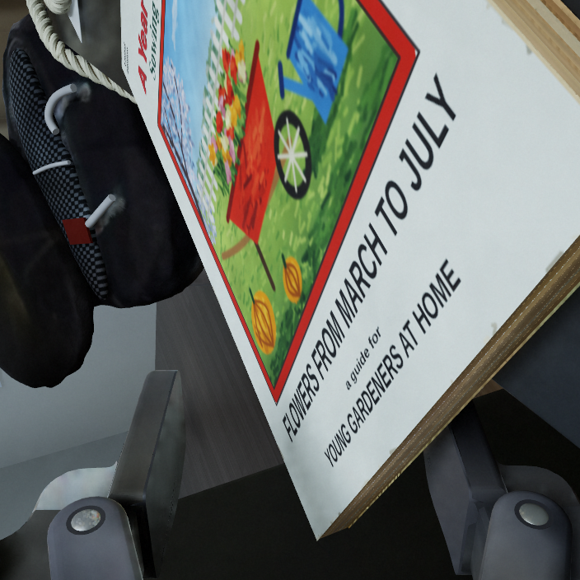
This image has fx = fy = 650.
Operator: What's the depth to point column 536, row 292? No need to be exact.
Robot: 8 cm.
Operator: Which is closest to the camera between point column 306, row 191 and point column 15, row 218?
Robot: Point column 306, row 191.
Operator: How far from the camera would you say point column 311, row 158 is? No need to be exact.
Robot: 12 cm.
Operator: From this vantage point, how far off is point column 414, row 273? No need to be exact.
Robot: 10 cm.
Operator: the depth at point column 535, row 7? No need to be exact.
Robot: 7 cm.
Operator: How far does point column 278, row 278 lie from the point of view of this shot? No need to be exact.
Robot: 15 cm.
